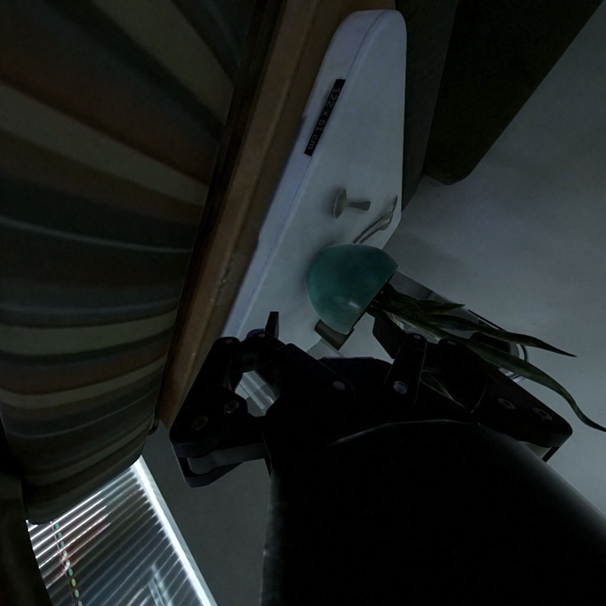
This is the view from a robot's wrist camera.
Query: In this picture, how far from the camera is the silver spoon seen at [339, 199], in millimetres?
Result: 223mm
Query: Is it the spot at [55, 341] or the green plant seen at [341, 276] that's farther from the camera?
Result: the green plant seen at [341, 276]
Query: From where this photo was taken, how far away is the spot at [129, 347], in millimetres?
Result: 173mm
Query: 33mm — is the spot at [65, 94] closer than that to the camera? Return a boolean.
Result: false
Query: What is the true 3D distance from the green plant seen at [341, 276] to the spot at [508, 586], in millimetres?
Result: 219mm
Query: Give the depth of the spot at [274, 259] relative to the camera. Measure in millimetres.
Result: 195mm
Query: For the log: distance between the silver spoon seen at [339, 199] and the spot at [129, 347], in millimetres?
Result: 282mm
